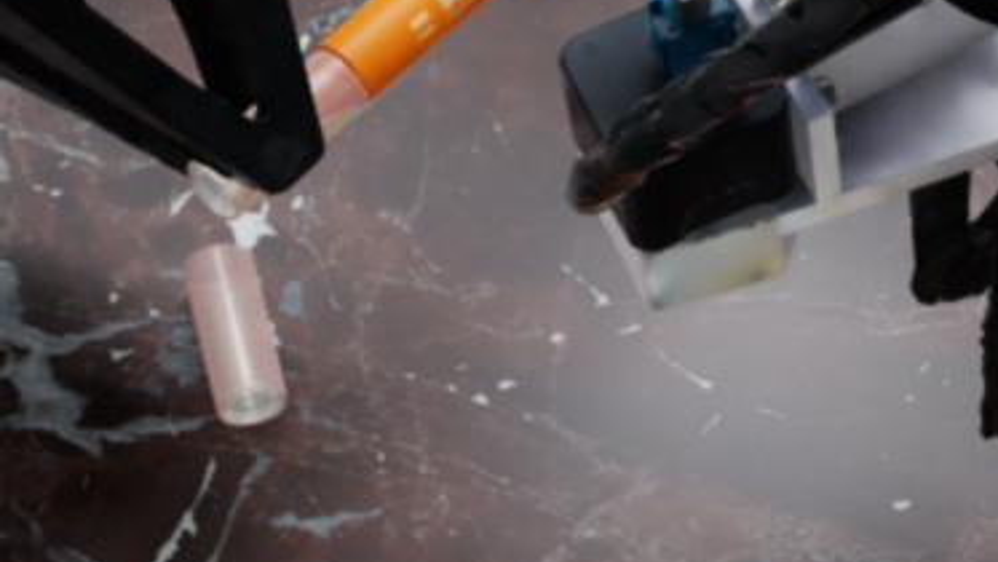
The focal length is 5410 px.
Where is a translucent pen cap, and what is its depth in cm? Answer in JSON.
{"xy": [228, 317], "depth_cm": 108.6}
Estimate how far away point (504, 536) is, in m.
1.07
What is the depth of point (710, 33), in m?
0.88
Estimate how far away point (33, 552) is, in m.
1.08
